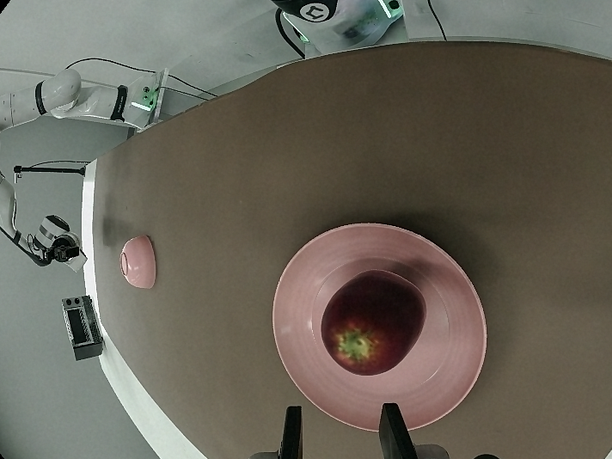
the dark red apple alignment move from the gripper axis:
2.1 cm to the right / 2.0 cm up.
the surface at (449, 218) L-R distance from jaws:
9.7 cm to the right.
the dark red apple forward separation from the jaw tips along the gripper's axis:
4.3 cm.
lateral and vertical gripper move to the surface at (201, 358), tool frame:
20.8 cm to the left / 15.6 cm down.
